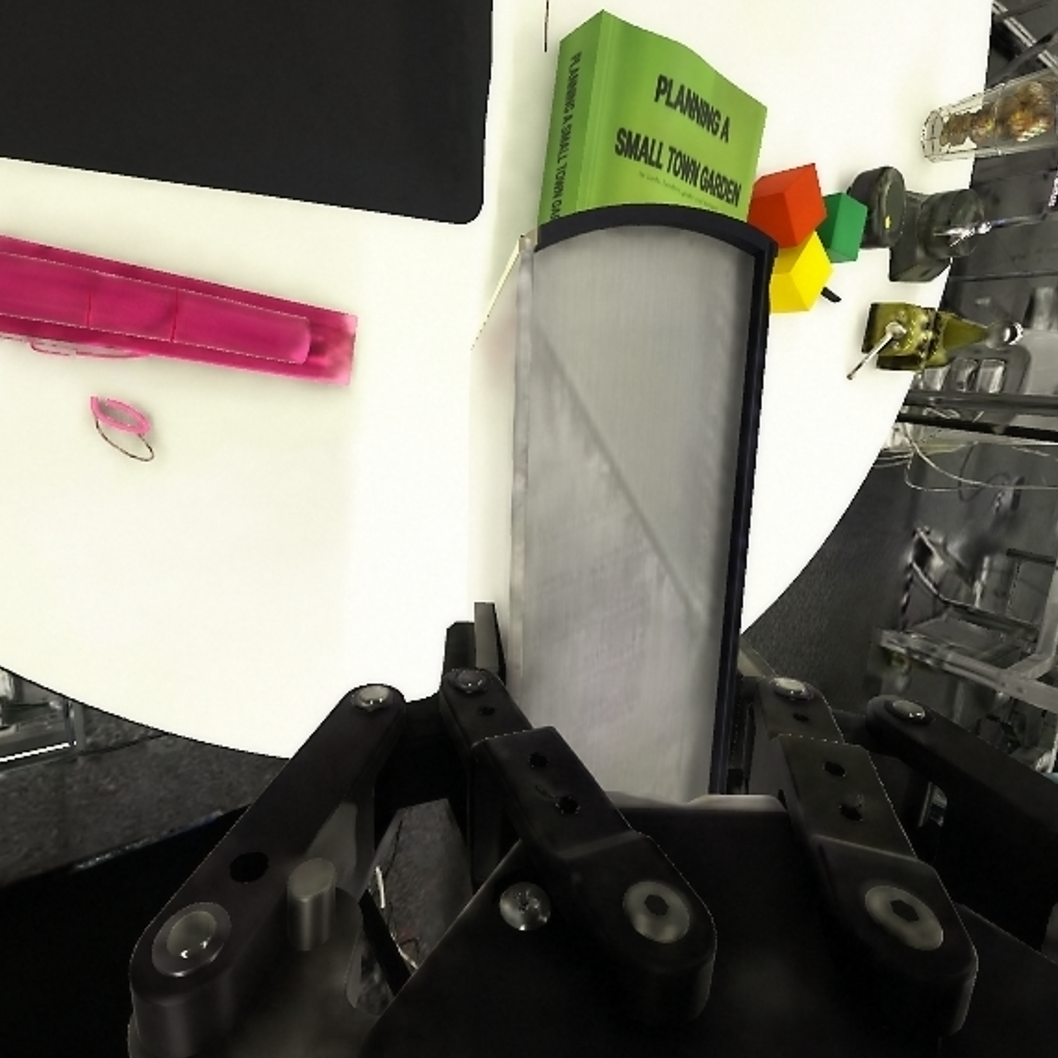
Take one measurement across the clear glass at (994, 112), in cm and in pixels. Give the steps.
Actual size ≈ 6.9 cm
Edges: (991, 87), (1001, 153)
Size in pixels = √((1001 − 991)² + (153 − 87)²) = 67 px
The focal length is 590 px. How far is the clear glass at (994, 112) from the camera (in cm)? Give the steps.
Distance = focal length × actual size / size in pixels = 590 × 6.9 / 67 = 60.8 cm
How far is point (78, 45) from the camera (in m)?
0.277
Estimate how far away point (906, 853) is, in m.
0.071
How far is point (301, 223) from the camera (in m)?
0.345
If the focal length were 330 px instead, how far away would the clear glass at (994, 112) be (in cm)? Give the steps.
Distance = focal length × actual size / size in pixels = 330 × 6.9 / 67 = 34.0 cm
